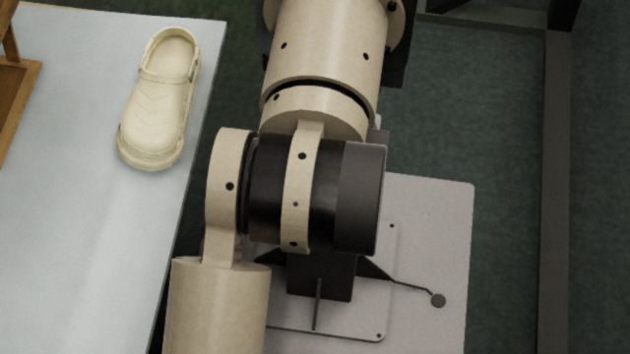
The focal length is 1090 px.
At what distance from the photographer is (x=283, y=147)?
102.1 cm

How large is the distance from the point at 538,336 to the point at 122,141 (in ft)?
3.333

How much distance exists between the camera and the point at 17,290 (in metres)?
1.609

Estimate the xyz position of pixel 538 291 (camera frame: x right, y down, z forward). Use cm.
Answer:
(47.8, 24.5, 232.7)

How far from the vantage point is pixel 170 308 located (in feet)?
3.416

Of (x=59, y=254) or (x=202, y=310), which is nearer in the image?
(x=202, y=310)

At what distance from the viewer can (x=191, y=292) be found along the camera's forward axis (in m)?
1.021

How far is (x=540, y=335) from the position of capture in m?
2.265

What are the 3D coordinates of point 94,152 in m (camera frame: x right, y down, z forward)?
(-0.354, -0.039, 1.755)

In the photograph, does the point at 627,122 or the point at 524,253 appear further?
the point at 627,122

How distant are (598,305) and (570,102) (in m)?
0.556

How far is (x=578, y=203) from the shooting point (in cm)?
249.5

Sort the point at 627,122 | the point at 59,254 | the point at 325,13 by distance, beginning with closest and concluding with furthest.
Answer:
the point at 325,13 < the point at 59,254 < the point at 627,122

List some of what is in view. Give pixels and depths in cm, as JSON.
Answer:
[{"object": "beige clog", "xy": [176, 79], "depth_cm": 172.9}]

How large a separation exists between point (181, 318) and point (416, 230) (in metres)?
1.105

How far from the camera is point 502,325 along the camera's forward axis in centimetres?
231.0

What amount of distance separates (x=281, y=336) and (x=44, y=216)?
1.628 feet

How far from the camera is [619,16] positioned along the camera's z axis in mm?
2832
